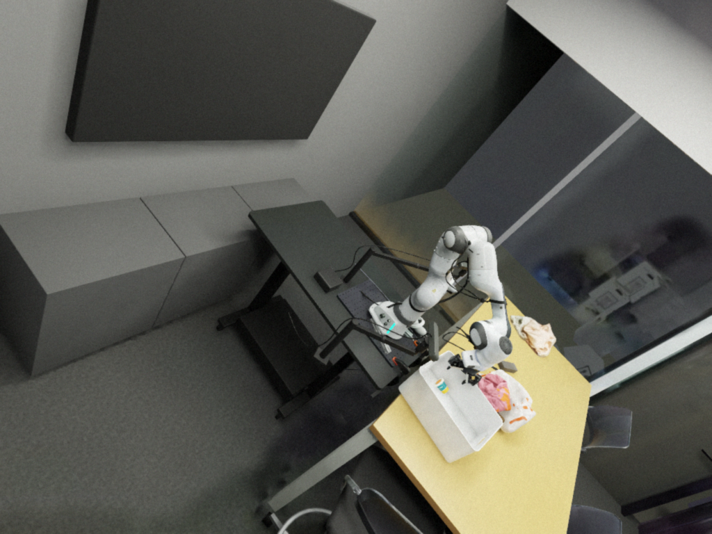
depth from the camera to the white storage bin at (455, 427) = 5.3 feet
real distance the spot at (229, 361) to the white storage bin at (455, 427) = 5.0 feet
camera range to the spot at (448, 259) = 5.9 feet
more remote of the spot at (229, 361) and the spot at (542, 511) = the spot at (229, 361)
